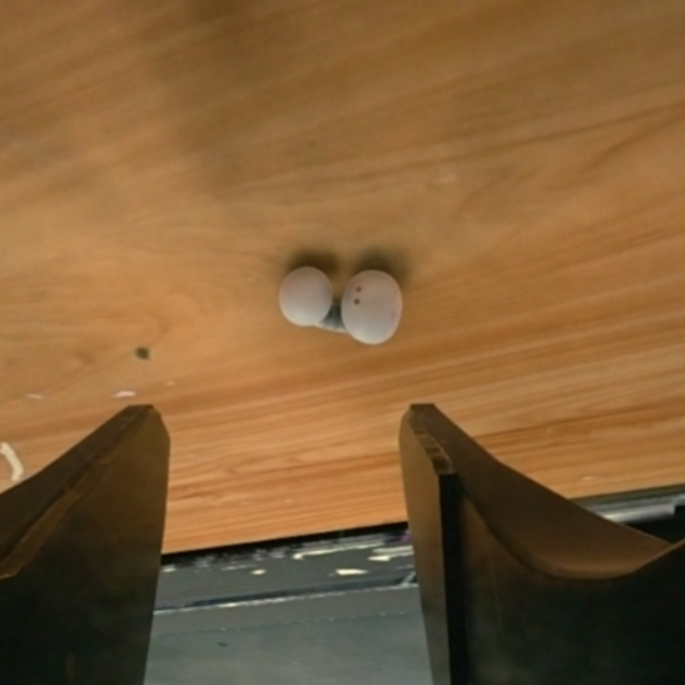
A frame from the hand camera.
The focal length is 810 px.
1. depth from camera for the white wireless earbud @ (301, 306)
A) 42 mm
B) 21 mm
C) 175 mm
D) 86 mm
C
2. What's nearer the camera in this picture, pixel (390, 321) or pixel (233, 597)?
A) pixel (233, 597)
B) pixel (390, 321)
B
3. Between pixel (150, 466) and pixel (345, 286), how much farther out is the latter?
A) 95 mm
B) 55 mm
B
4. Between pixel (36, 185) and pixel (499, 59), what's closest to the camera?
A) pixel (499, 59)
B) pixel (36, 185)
A
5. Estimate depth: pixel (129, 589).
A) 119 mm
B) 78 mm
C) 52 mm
A
